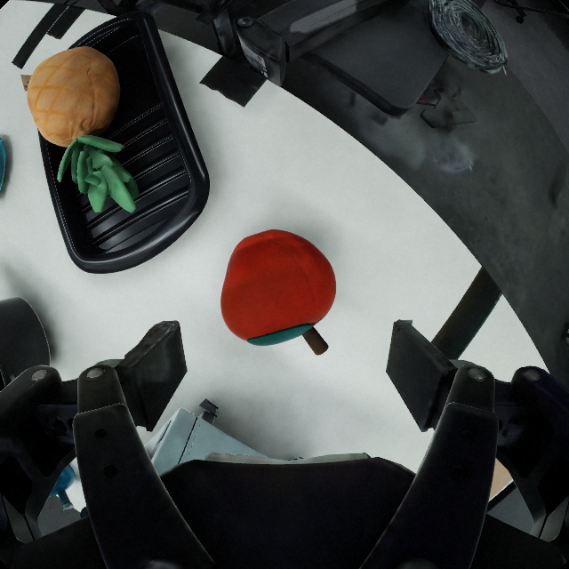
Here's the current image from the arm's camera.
Input: What planar nudge makes the fingers point straight at the orange toy @ (80, 76), in inches? A rough figure will do.
Output: About 6 in left and 7 in up.
Input: Along the approach vector, what's the offset from the TCP to the orange toy @ (80, 76), in inches? A rough figure will do.
Output: 2 in along the approach axis.
Input: How far away does the red toy fruit sit from the point where this was shot, in inches? A rough figure will do.
Output: Its depth is about 6 in.
